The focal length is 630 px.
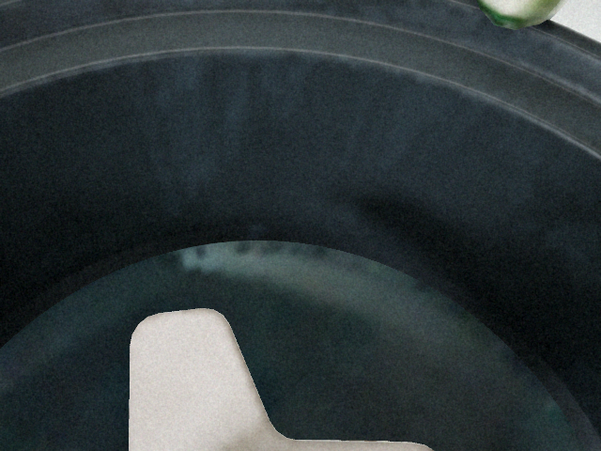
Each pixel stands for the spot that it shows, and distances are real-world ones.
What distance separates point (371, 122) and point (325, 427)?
0.279 ft

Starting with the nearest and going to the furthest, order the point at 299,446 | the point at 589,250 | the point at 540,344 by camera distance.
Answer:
the point at 299,446, the point at 589,250, the point at 540,344

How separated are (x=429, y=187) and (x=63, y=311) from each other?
95 millimetres

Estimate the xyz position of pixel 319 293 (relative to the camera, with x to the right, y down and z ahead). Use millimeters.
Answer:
(5, 18, 164)

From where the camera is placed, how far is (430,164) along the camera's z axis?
0.414ft

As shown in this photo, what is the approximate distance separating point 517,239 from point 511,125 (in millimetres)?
31

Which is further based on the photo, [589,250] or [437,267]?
[437,267]

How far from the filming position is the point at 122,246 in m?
0.157

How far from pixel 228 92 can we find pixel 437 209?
2.05 inches

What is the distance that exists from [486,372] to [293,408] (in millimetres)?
50

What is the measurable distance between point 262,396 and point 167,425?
67mm

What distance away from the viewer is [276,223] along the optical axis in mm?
160

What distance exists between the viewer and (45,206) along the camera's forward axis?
13.2 centimetres

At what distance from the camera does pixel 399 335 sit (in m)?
0.162

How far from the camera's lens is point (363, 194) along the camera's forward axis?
0.143 metres

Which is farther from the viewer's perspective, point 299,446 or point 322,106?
point 322,106

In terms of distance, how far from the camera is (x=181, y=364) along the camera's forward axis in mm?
104

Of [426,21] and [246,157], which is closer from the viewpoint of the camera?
[426,21]

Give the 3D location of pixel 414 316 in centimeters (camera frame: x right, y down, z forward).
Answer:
(2.9, 2.3, 16.1)

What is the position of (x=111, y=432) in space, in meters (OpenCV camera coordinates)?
(-0.048, 0.052, 0.160)

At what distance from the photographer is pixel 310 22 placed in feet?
0.359

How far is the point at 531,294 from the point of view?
0.140 m

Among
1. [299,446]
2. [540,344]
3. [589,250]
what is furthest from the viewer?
[540,344]
